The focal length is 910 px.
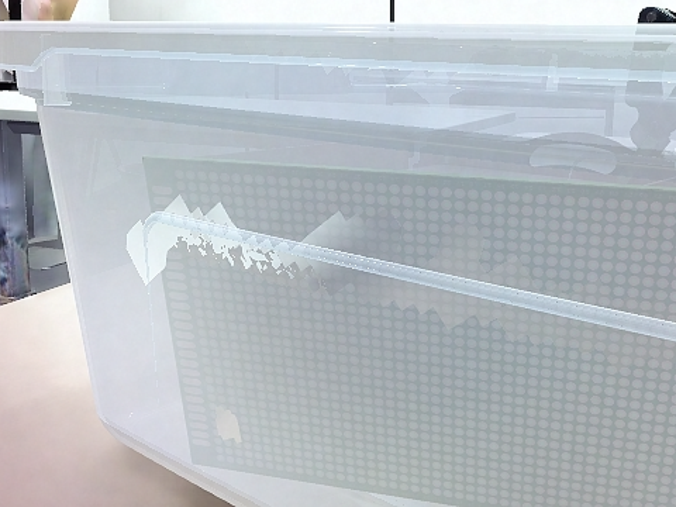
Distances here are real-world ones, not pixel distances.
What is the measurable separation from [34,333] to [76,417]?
8.7 cm

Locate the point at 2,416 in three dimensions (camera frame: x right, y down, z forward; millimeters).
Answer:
(-97, 47, 266)

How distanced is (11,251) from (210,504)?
5.889ft

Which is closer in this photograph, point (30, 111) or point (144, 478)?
point (144, 478)

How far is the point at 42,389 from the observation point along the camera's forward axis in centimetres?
28.7

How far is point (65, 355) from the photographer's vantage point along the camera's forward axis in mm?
318

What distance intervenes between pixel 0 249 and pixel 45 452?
5.786 ft

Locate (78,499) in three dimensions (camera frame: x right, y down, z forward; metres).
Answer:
(-0.062, 0.058, 0.218)

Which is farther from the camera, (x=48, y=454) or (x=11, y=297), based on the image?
(x=11, y=297)

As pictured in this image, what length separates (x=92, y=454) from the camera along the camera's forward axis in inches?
9.54

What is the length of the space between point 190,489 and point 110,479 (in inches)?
0.83

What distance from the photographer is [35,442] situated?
24.9 cm

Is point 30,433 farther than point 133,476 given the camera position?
Yes

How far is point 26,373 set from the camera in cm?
30.0

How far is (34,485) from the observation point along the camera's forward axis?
22.5 cm

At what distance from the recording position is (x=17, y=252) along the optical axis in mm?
1906

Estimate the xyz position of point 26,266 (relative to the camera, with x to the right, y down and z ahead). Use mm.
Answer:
(-653, 28, 1933)

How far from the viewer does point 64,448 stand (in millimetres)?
245

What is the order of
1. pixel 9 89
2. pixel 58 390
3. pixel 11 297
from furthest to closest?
pixel 9 89
pixel 11 297
pixel 58 390

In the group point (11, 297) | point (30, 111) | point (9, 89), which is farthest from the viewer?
point (9, 89)

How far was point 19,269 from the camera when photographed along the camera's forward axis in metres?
1.915

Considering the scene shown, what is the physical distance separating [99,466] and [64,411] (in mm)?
40
